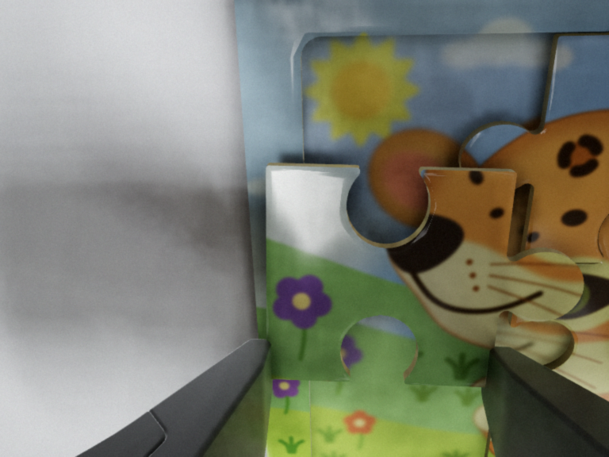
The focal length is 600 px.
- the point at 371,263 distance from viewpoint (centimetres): 10
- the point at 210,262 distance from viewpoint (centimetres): 12
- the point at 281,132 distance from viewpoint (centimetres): 11
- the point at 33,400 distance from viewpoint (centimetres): 14
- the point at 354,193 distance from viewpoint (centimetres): 11
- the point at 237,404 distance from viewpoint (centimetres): 8
